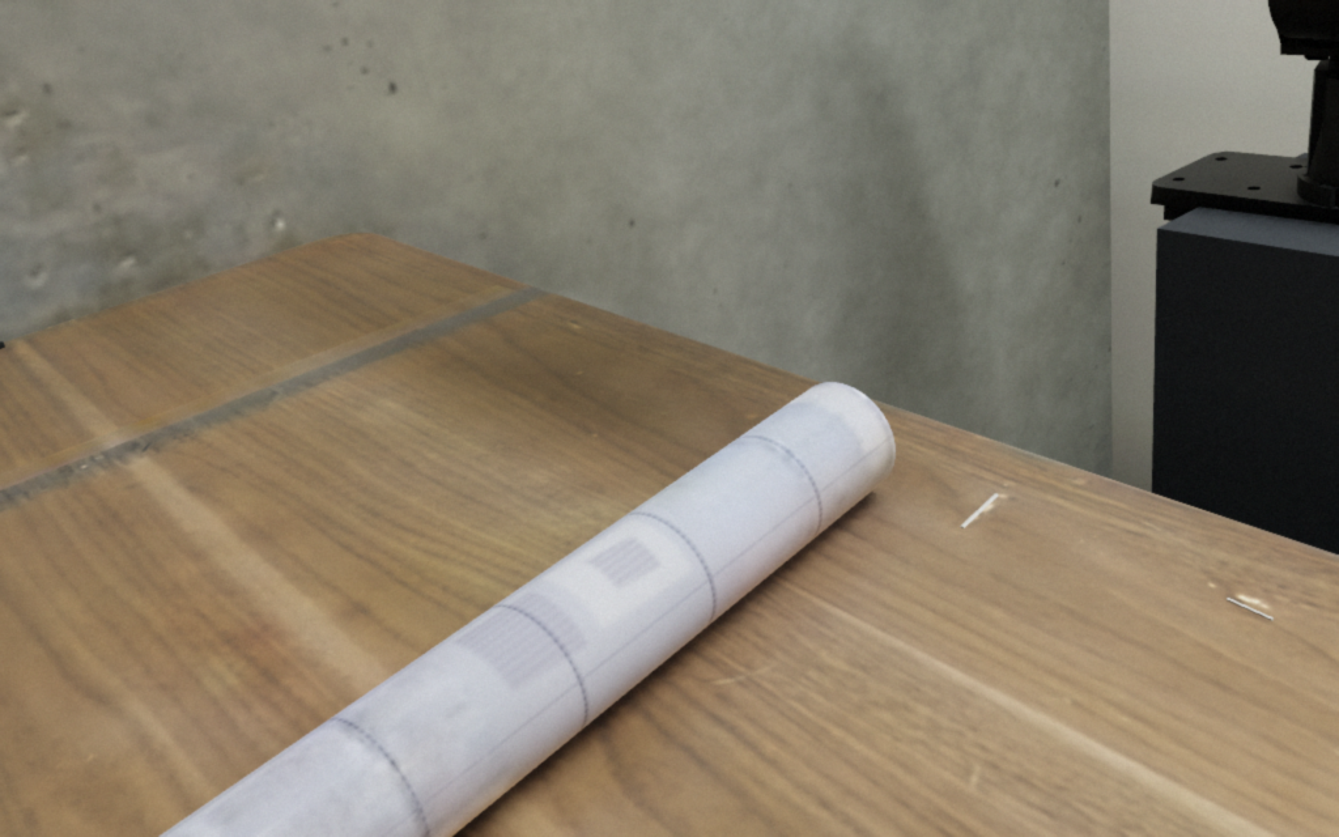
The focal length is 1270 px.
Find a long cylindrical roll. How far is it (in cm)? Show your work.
Position in the image: (570, 632)
Opposite edges: (503, 599), (588, 723)
Size in pixels = √((588 − 503)² + (723 − 599)²) = 150 px
Actual size ≈ 3.7 cm
Depth = focal length × actual size / size in pixels = 1270 × 3.7 / 150 = 31.3 cm
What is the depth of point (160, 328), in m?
0.69
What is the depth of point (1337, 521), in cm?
59.6
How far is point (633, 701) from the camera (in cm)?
33.8
